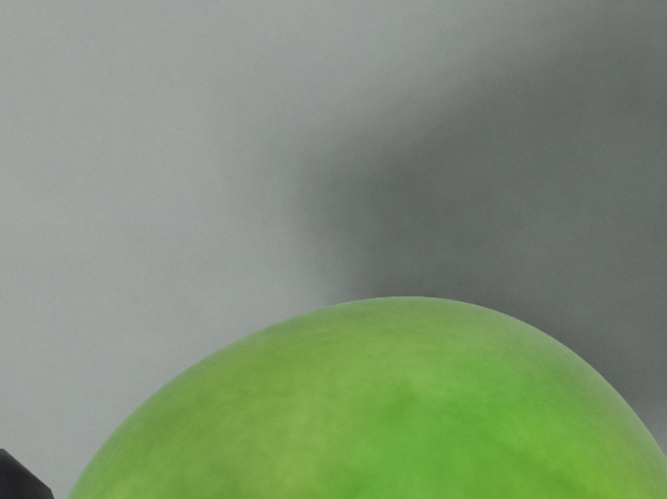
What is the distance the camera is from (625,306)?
16.3 centimetres

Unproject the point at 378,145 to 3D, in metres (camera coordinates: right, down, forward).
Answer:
(0.007, -0.016, 0.160)

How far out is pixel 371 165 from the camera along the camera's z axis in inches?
6.37

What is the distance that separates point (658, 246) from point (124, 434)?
0.282 ft

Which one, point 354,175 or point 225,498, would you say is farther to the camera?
point 354,175

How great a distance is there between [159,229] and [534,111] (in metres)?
0.07

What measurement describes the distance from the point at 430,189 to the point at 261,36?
1.35 inches

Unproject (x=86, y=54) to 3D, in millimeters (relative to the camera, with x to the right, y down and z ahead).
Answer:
(-39, -31, 165)

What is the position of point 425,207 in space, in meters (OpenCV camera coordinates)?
(0.014, -0.007, 0.163)

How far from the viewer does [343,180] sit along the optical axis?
0.17m

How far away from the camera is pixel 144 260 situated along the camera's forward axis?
18.6 centimetres

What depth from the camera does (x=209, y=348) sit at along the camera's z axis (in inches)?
7.63

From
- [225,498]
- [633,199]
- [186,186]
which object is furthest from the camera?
[186,186]

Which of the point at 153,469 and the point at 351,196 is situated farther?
the point at 351,196

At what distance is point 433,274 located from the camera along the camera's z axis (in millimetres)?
170

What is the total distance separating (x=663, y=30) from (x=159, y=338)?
107 millimetres

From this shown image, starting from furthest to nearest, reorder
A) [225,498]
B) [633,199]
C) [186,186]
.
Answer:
[186,186] → [633,199] → [225,498]

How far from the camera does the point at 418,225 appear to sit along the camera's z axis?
0.17 metres

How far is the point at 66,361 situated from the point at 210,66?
0.253ft

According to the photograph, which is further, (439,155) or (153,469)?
(439,155)

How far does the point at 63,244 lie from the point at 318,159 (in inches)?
2.16

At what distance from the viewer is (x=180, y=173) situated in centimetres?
17.3

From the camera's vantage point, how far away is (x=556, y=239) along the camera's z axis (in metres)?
0.16
